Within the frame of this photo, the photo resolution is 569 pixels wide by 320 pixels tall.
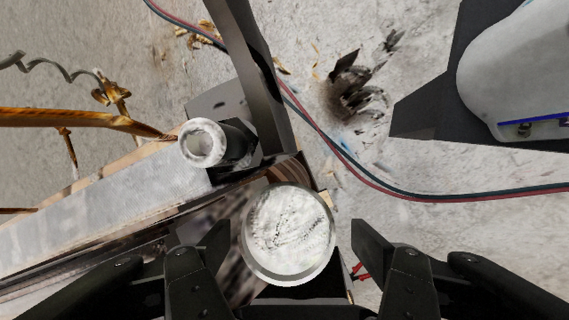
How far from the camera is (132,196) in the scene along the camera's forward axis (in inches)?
4.67

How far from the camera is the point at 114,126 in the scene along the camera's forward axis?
0.106 meters

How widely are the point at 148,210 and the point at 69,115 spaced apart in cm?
6.8

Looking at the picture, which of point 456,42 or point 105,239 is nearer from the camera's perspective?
point 105,239

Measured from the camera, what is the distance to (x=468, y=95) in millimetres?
225

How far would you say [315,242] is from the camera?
0.427 feet

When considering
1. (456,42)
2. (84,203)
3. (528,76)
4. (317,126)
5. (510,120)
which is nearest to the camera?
(84,203)

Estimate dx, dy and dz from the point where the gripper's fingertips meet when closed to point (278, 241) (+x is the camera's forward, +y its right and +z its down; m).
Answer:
(0.004, -0.009, 0.013)

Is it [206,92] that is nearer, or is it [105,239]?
[206,92]

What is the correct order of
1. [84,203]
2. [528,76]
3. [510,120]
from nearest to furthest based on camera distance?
[84,203] → [528,76] → [510,120]

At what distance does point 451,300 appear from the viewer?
0.060 metres

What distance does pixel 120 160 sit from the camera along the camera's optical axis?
207 mm

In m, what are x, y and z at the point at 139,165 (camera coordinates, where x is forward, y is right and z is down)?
(0.116, -0.102, 0.004)

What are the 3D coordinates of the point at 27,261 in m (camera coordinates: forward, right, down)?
(0.143, -0.223, 0.088)

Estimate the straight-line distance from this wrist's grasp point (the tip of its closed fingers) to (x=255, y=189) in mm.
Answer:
54

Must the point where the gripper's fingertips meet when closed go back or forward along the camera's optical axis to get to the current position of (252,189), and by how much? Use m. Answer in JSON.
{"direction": "forward", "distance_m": 0.031}

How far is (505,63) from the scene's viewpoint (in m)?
0.183

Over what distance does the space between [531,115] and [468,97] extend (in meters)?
0.059

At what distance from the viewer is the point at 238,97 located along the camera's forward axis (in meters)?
0.092

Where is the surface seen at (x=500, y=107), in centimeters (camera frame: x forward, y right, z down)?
(20.4, 26.6, -6.5)

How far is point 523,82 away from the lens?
0.575 ft

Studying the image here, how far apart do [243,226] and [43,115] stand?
0.124 metres

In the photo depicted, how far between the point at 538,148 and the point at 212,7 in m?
0.400

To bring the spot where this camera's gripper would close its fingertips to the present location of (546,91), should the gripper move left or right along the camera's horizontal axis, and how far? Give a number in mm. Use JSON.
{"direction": "right", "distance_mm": 256}

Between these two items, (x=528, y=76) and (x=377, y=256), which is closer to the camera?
(x=377, y=256)

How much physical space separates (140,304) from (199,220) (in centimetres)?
6.0

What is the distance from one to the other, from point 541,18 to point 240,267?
1.163 ft
